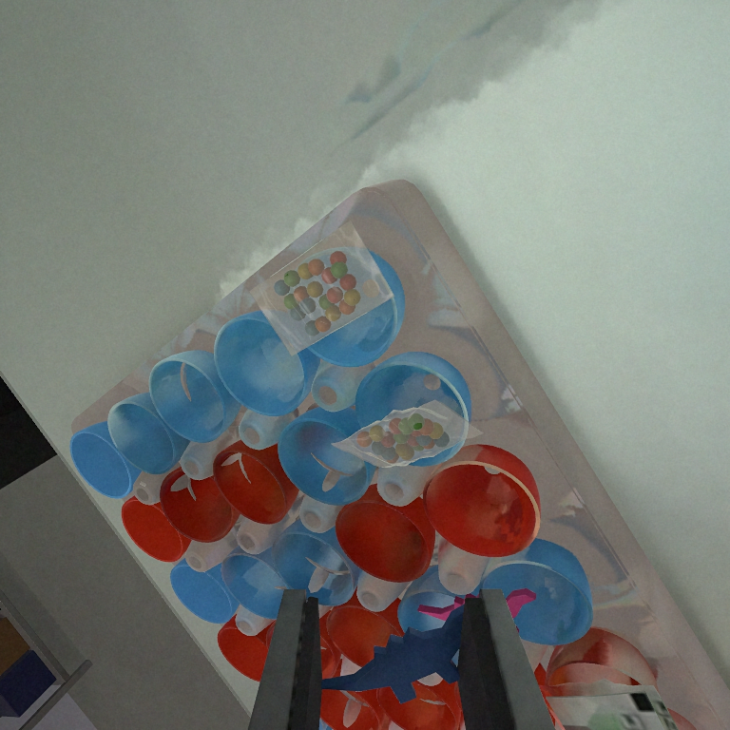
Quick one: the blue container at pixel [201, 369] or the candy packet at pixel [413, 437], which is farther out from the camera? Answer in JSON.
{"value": "blue container"}
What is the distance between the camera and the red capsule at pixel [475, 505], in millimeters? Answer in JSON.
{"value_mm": 149}
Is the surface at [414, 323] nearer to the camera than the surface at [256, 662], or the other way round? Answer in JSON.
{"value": "surface at [414, 323]"}
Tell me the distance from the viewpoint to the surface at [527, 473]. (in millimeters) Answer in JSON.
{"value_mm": 129}
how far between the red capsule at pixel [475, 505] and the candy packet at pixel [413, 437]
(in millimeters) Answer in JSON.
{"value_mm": 46}
